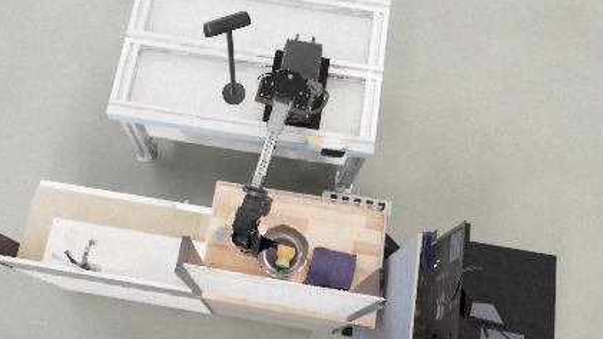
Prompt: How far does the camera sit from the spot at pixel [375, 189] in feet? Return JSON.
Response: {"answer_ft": 6.6}

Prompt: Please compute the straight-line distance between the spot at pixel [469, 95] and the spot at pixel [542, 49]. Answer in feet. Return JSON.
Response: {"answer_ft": 1.1}

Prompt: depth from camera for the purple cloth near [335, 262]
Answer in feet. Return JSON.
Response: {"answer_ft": 4.6}

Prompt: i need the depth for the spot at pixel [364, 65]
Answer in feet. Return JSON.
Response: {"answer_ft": 5.2}

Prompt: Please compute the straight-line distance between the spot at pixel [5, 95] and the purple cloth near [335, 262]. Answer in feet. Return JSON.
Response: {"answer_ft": 4.3}

